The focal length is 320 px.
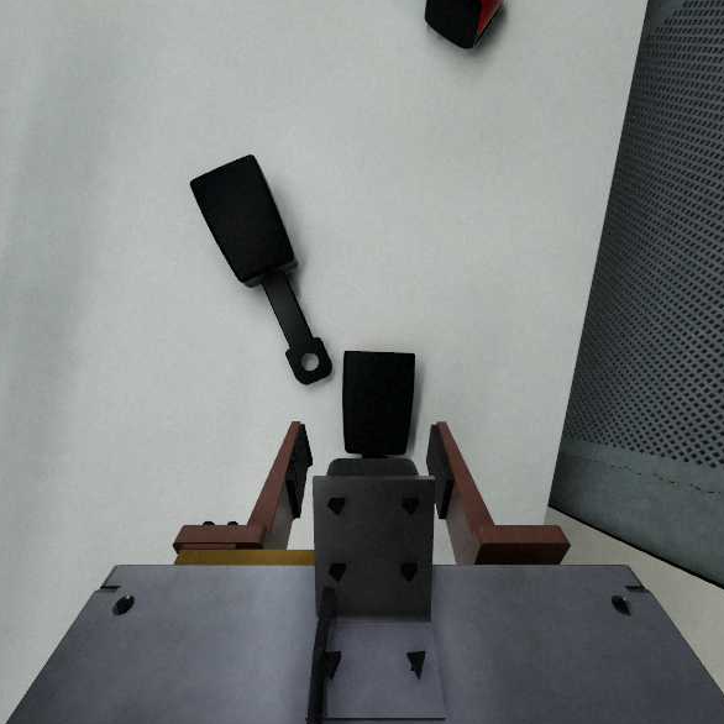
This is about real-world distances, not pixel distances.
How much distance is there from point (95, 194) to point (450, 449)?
12.76 inches

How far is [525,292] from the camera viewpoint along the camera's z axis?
9.92 inches

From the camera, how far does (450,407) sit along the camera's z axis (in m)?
0.244

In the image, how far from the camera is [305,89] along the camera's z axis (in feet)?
0.891

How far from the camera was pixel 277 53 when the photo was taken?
0.275 meters

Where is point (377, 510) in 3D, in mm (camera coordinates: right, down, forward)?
(4, 34, 68)

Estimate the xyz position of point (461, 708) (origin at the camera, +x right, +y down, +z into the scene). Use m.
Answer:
(0.020, 0.069, 0.056)

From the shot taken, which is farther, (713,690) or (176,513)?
(176,513)

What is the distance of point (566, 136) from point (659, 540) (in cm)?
29.4

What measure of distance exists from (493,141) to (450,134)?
34 mm

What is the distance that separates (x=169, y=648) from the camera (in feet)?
0.215

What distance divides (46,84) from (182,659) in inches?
15.93

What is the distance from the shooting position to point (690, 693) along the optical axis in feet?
0.188

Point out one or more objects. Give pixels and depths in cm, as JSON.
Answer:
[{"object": "black seat belt buckle", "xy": [377, 423], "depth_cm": 21.5}]

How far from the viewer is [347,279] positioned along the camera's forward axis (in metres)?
0.256

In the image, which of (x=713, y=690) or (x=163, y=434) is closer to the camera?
(x=713, y=690)

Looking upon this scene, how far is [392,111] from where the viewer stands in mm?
269

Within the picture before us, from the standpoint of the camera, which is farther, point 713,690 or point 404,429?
point 404,429
